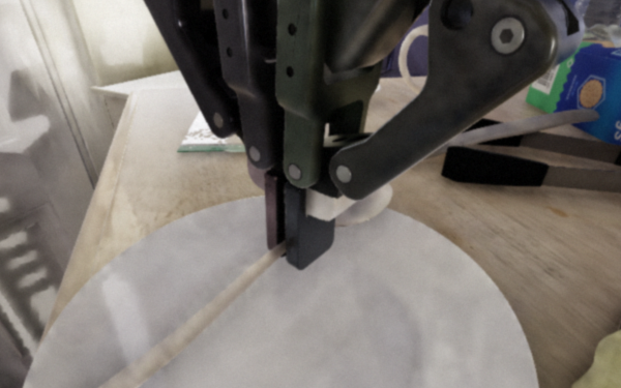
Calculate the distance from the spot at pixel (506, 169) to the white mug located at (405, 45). I'd say 24.1 cm.
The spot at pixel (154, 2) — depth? 11.6 cm.
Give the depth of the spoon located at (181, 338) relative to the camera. The camera is 10.4 cm from the spoon located at (181, 338).
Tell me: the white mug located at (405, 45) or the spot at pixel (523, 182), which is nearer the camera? The spot at pixel (523, 182) is closer.
